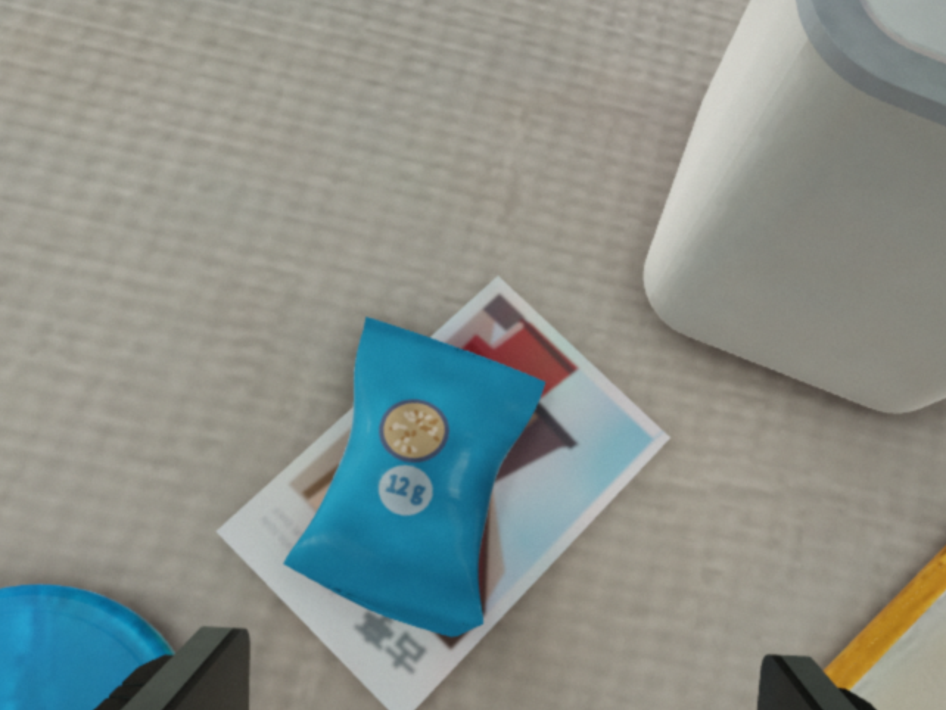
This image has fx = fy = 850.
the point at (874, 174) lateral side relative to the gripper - Right
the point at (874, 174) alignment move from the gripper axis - Right 92 mm and up 98 mm
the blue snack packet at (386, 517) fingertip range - 143 mm
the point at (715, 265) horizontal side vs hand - Right
